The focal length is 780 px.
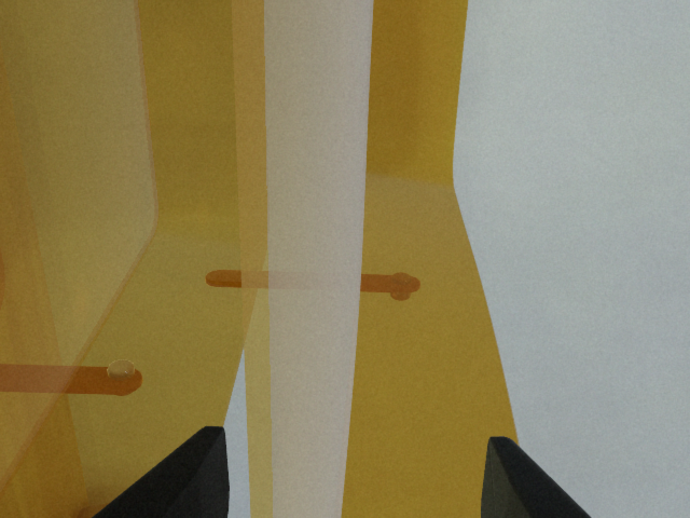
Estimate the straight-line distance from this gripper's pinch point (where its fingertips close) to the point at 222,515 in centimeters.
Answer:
2.0

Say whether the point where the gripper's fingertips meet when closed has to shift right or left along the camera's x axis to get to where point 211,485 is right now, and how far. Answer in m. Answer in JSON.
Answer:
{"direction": "left", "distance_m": 0.019}

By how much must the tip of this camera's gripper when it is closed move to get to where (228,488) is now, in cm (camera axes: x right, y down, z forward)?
(-1.9, 0.4, 0.1)

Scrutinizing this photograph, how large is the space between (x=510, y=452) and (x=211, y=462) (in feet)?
0.128

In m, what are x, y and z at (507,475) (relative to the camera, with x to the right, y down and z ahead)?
(0.020, 0.026, 0.094)

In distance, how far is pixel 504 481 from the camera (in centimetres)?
9.6

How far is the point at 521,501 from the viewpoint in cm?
8.6

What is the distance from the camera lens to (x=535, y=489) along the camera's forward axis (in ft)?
0.292

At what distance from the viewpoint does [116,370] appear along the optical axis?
245 mm

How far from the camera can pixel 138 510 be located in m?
0.081

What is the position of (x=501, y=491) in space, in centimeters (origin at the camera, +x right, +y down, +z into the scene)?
(2.0, 2.9, 9.7)

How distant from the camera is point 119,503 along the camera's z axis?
8.3 centimetres

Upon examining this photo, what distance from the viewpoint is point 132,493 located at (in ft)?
0.280

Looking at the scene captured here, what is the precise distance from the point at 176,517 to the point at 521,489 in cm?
3.9

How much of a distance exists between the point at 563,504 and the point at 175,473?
0.044 meters

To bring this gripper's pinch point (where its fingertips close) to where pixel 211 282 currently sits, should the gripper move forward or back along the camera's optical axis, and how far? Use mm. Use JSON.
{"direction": "forward", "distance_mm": 194}

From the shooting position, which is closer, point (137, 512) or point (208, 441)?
point (137, 512)

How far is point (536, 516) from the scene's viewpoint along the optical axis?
82 millimetres

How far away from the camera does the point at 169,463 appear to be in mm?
94

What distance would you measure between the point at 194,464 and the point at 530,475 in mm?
41

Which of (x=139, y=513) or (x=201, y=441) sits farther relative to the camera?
(x=201, y=441)

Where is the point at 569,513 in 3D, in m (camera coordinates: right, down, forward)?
(0.024, 0.027, 0.083)
